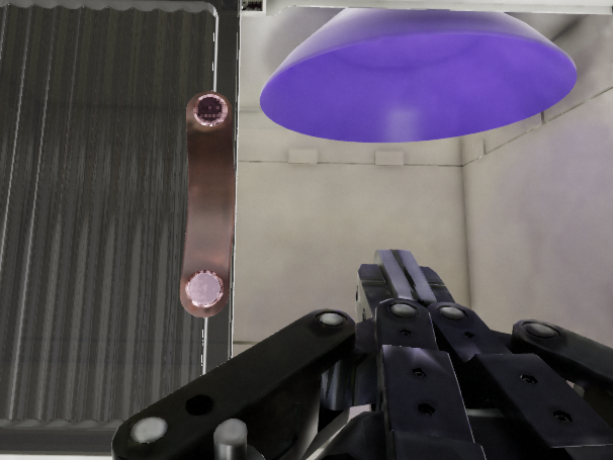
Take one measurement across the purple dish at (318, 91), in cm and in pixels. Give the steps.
True size ≈ 18.7 cm
Opposite edges: (271, 75), (576, 75)
Size in the image = 576 − 271 = 305 px
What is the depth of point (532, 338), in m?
0.105
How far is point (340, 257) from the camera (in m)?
0.488
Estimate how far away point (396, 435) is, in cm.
6.9
